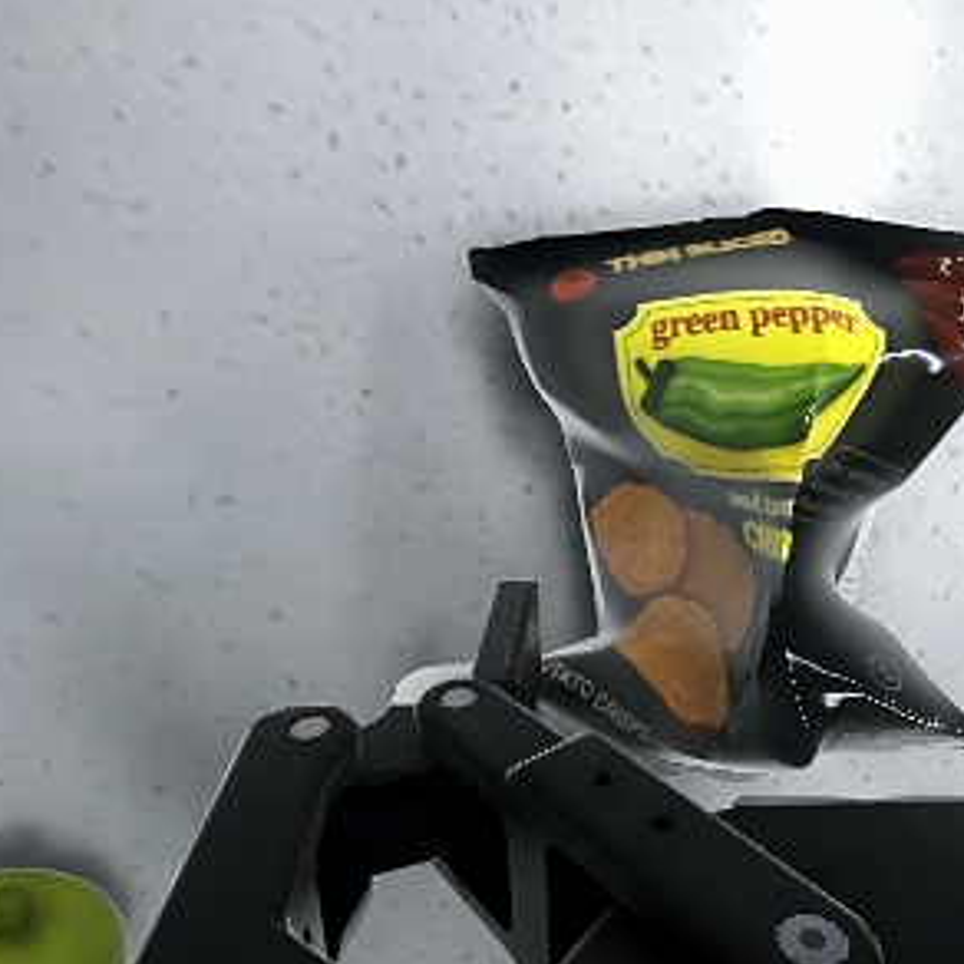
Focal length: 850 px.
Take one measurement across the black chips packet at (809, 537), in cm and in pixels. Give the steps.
Physical span: about 12.3 cm
Opposite edges: (768, 208), (836, 752)
Span in pixels = sqrt((836 - 768)^2 + (752 - 208)^2) = 548 px
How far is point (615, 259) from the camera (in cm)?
18.5
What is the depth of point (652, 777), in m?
0.091
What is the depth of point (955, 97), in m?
0.206
